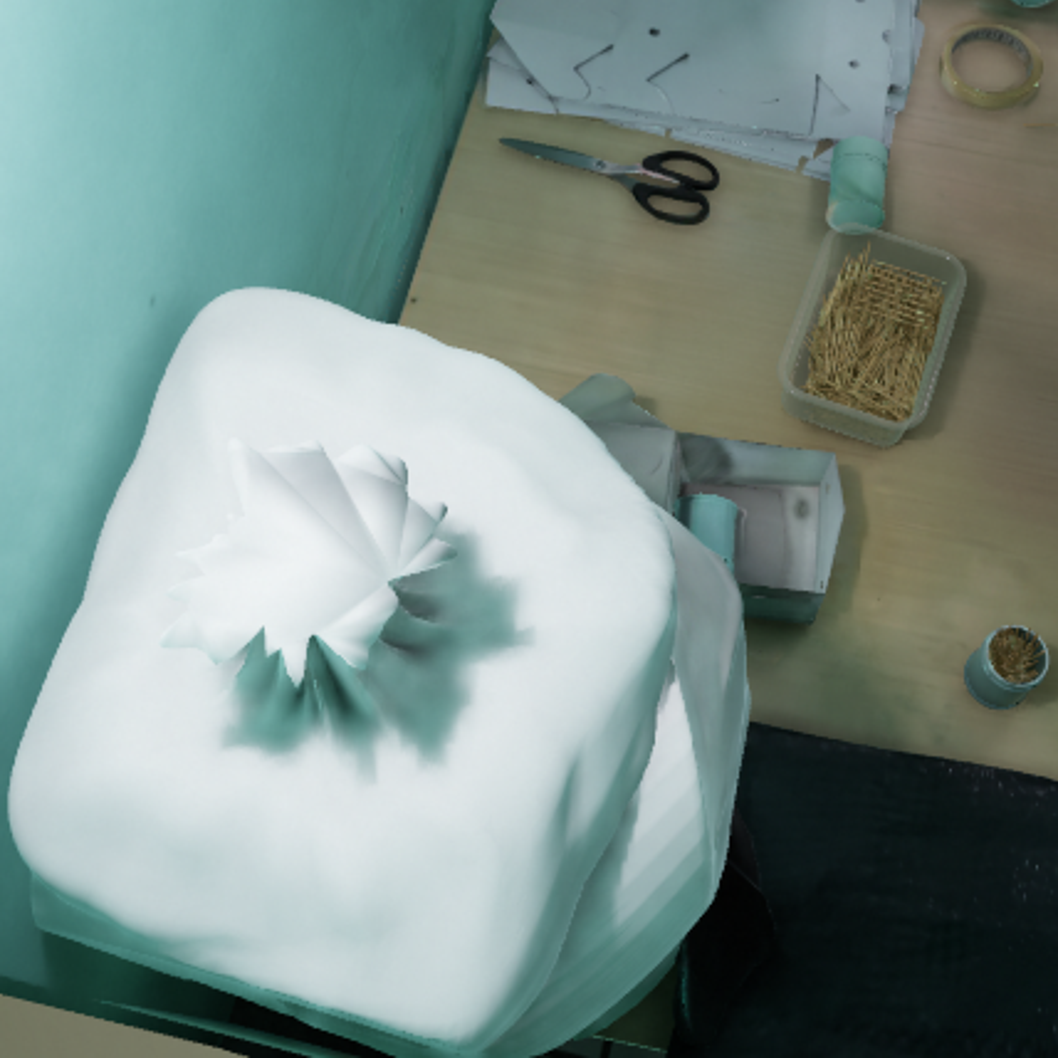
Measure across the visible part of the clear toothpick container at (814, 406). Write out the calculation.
Actual size ≈ 17.2 cm
Opposite edges: (837, 432), (902, 237)
Size in the image = sqrt((902 - 837)^2 + (432 - 237)^2) = 206 px
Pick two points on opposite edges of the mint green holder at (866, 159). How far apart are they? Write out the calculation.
Actual size ≈ 4.5 cm
Opposite edges: (831, 180), (884, 183)
Size in the image = sqrt((884 - 831)^2 + (183 - 180)^2) = 53 px
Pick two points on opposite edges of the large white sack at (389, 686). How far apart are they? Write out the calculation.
Actual size ≈ 32.9 cm
Opposite edges: (89, 579), (731, 810)
Size in the image = sqrt((731 - 89)^2 + (810 - 579)^2) = 682 px
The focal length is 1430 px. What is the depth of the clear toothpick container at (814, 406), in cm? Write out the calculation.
Depth = focal length * actual size / size in the image = 1430 * 17.2 / 206 = 119.4 cm
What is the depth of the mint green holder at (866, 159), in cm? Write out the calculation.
Depth = focal length * actual size / size in the image = 1430 * 4.5 / 53 = 121.4 cm
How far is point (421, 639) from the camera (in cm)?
62.0
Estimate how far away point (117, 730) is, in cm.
60.1
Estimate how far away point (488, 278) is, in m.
1.20
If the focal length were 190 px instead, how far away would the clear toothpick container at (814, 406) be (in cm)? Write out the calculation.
Depth = focal length * actual size / size in the image = 190 * 17.2 / 206 = 15.9 cm
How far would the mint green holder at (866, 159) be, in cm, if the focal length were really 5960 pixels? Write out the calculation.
Depth = focal length * actual size / size in the image = 5960 * 4.5 / 53 = 506.0 cm
